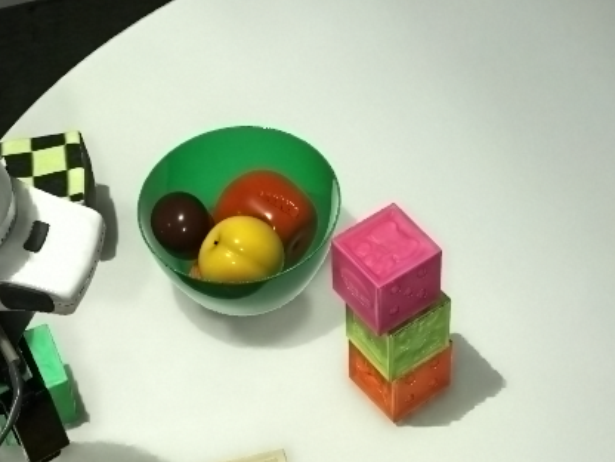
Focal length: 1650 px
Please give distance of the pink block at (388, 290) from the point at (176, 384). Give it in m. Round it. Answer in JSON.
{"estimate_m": 0.2}
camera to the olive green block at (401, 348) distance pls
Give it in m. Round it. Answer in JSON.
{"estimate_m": 1.1}
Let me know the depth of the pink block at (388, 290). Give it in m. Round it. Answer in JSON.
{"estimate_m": 1.1}
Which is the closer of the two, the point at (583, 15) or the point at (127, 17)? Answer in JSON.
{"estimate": "point at (583, 15)"}
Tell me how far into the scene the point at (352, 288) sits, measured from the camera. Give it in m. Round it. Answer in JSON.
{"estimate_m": 1.1}
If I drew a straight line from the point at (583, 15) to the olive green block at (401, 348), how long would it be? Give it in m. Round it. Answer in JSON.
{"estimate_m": 0.5}
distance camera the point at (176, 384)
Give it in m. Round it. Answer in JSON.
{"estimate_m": 1.2}
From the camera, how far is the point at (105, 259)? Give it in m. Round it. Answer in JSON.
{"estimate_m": 1.3}
